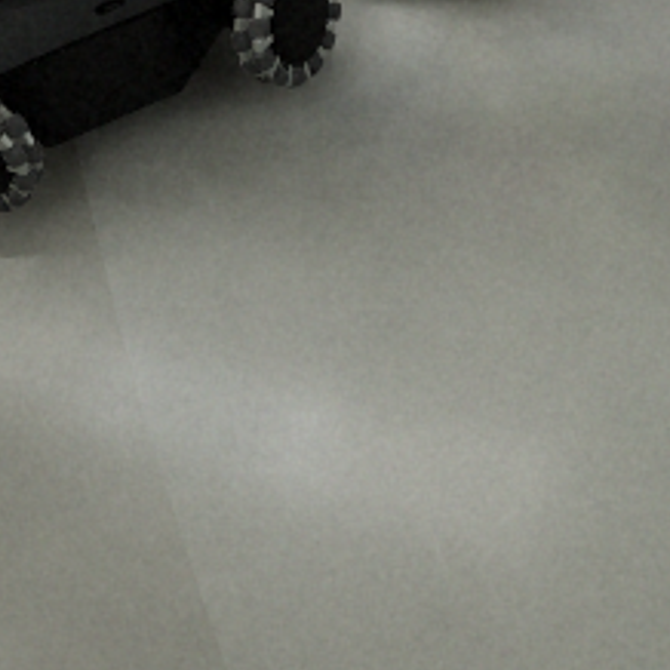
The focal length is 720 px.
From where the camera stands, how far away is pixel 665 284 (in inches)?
21.19

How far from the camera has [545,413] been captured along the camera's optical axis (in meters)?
0.498

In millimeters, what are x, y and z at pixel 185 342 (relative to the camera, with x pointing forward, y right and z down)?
(576, -119, 8)

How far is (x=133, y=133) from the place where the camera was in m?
0.741

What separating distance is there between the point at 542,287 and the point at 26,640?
1.521ft

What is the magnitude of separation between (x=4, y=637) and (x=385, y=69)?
0.651m

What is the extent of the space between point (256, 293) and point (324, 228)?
0.085m

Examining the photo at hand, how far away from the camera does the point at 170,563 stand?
0.473 m

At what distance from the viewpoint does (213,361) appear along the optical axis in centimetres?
56.3

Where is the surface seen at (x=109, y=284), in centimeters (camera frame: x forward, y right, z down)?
(62.3, -20.1, -4.2)

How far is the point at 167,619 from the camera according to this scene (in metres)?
0.451

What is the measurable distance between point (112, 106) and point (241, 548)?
0.474 metres

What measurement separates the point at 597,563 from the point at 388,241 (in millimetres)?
313

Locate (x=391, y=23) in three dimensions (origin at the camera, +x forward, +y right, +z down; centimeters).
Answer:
(79.1, 7.1, -36.3)

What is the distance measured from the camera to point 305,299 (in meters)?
0.584

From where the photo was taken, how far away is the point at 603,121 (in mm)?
649

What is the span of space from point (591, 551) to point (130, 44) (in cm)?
60.5

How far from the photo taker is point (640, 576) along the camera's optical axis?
0.422 metres
